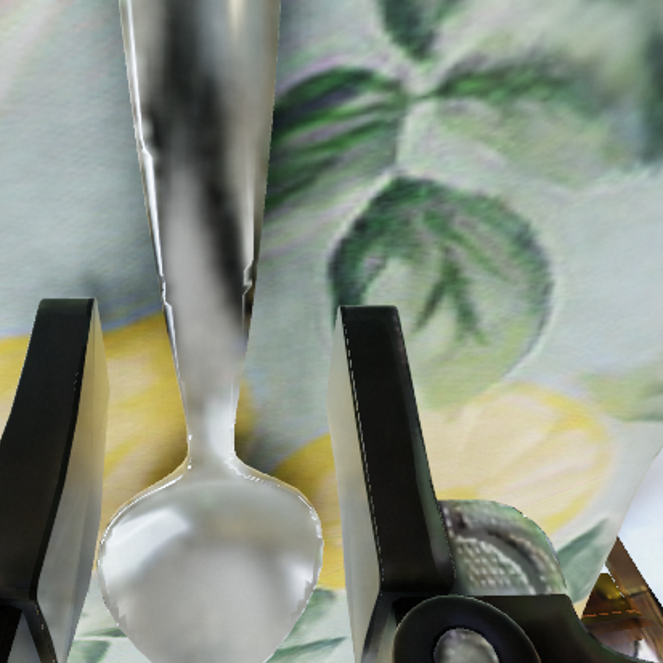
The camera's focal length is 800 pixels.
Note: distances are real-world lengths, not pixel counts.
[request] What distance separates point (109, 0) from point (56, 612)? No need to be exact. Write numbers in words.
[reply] six centimetres
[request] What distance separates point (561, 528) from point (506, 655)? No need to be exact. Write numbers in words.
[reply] thirteen centimetres
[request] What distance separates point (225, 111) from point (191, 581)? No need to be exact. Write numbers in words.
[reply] eleven centimetres
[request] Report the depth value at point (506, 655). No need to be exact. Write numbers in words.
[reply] seven centimetres
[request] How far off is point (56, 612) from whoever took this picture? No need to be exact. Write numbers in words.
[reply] eight centimetres
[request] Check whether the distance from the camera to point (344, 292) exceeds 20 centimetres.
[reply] nope
